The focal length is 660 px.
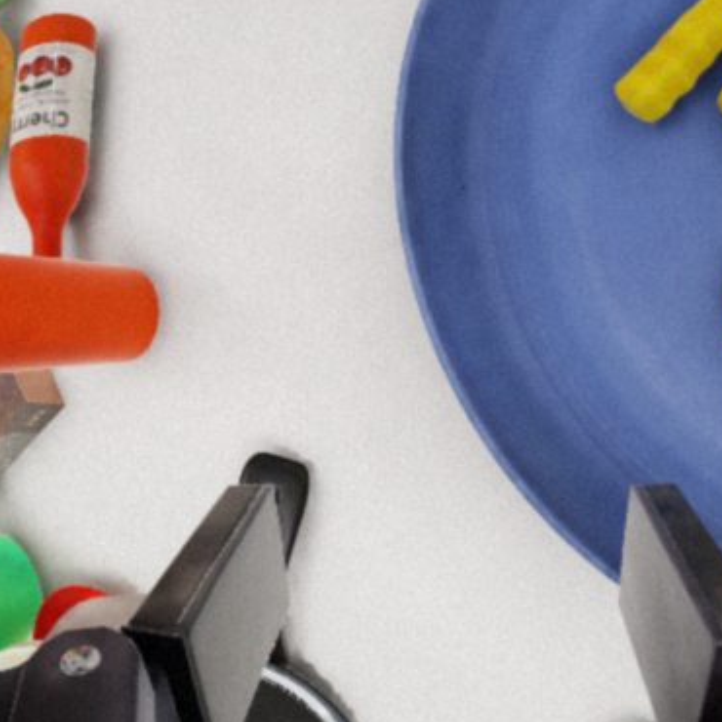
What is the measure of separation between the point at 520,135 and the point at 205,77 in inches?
4.67

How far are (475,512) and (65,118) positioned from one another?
0.20m

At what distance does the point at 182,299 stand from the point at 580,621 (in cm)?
16.6

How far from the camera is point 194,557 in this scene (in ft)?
0.24

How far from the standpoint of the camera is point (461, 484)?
18.8 cm

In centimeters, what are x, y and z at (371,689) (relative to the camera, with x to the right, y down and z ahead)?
(0.1, 10.9, 20.2)

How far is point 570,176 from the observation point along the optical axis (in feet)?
0.54

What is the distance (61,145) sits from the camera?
0.718 feet

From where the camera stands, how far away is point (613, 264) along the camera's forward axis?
6.30 inches

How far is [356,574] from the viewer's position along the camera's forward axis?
20.2 centimetres

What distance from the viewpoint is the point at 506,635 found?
184 mm

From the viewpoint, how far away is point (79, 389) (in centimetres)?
24.7

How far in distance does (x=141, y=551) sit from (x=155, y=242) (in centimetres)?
11.4

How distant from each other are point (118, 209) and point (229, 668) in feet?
0.67

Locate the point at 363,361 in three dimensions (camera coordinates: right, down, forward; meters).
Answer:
(0.001, 0.000, 0.198)

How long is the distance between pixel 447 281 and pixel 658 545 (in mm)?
98

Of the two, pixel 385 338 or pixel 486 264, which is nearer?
pixel 486 264

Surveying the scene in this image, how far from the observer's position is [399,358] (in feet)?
0.64

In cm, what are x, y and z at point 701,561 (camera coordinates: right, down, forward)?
(3.7, 2.2, 6.4)
